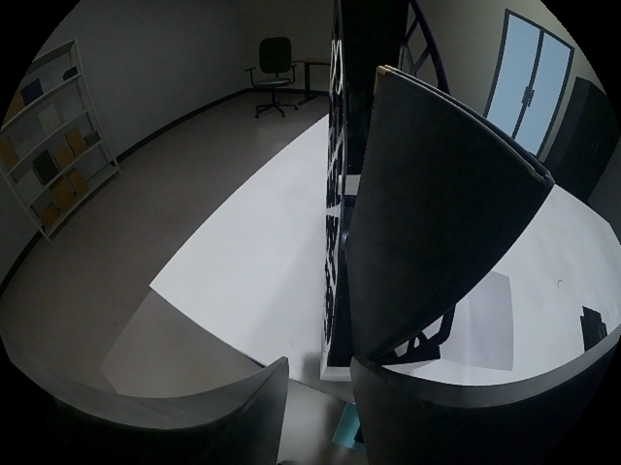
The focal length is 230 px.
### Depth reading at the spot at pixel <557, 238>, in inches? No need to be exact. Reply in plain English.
Its depth is about 11 inches.

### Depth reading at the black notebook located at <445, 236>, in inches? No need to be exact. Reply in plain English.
Its depth is about 3 inches.

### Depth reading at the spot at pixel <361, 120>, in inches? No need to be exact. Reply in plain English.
Its depth is about 9 inches.

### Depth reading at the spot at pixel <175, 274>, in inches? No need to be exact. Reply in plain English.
Its depth is about 10 inches.

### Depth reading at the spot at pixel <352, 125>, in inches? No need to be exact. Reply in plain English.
Its depth is about 10 inches.

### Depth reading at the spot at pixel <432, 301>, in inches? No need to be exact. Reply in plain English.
Its depth is about 3 inches.

